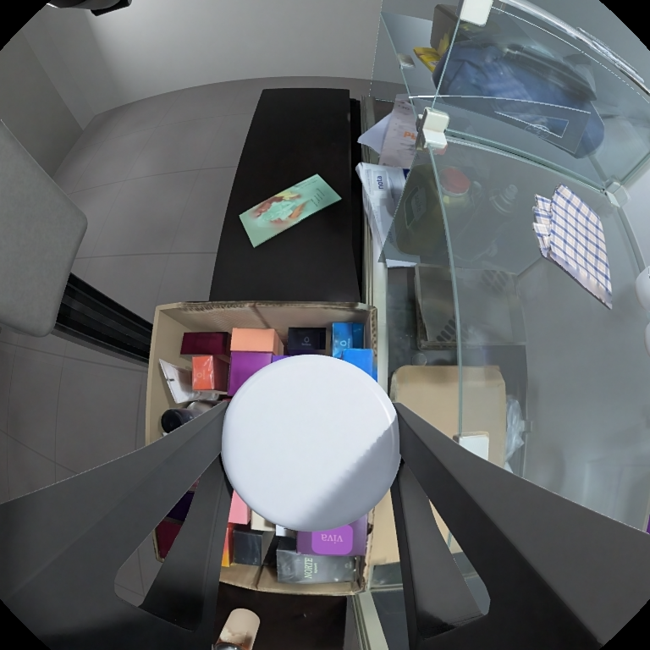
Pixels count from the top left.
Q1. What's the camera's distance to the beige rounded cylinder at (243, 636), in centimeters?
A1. 26.0 cm

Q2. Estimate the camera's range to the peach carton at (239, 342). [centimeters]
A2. 37.3 cm

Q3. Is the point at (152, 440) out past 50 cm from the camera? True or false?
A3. false

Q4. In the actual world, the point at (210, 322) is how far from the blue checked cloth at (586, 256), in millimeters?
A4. 464 mm

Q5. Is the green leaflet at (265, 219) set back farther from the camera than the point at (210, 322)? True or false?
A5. true

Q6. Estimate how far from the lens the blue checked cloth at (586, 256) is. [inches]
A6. 7.8 in

